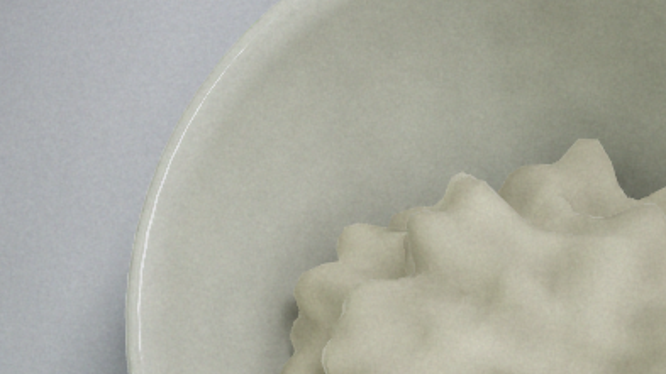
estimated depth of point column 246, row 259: 22.8 cm.
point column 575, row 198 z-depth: 22.5 cm.
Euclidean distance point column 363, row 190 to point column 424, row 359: 4.5 cm.
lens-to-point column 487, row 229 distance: 21.5 cm.
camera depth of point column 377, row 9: 22.0 cm.
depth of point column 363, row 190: 24.4 cm.
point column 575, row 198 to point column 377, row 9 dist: 4.1 cm.
